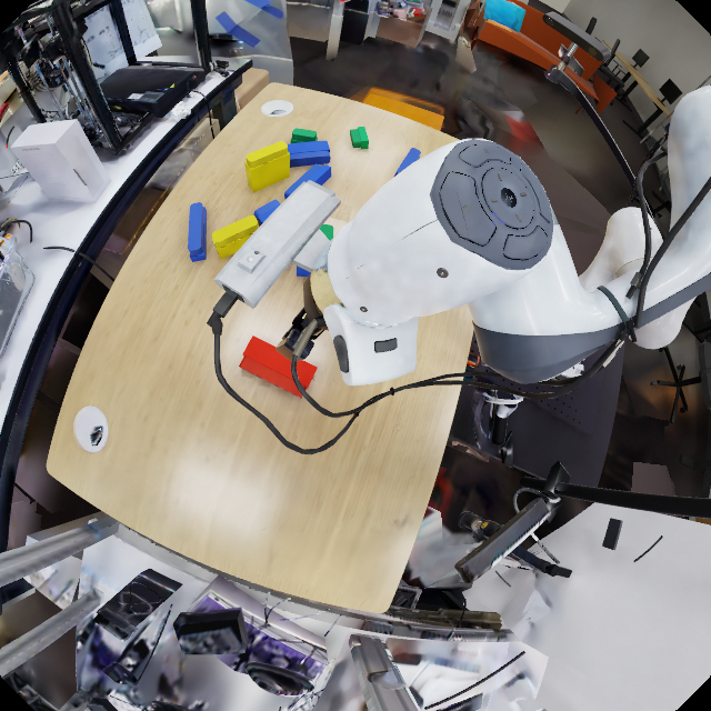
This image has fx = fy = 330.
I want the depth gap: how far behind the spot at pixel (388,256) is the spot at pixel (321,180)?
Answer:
Estimated 50.9 cm.
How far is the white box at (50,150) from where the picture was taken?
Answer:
Approximately 36.3 cm.
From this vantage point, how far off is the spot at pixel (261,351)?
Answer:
I'd say 55.0 cm.
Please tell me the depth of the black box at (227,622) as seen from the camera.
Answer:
That's 40.8 cm.
